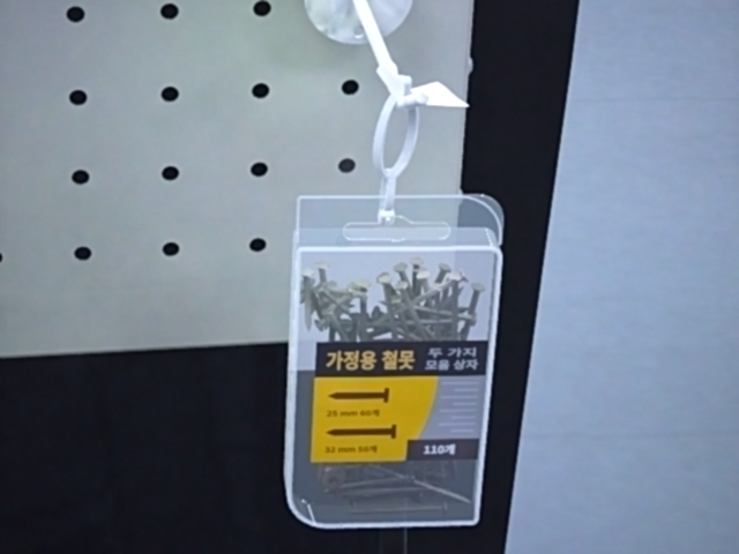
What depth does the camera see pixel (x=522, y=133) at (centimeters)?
About 81.9 cm from the camera.
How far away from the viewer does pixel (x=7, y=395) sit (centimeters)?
Roughly 84.9 cm from the viewpoint.
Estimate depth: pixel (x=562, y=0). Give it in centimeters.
79.3 cm from the camera.
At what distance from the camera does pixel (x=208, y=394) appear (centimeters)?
I'd say 86.0 cm.
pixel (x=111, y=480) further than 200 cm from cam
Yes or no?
No.
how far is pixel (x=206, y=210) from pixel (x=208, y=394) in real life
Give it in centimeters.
Somewhere around 13.7 cm.
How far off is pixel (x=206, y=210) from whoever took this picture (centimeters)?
Its depth is about 74.1 cm.
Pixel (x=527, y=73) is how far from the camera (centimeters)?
80.6 cm or so.
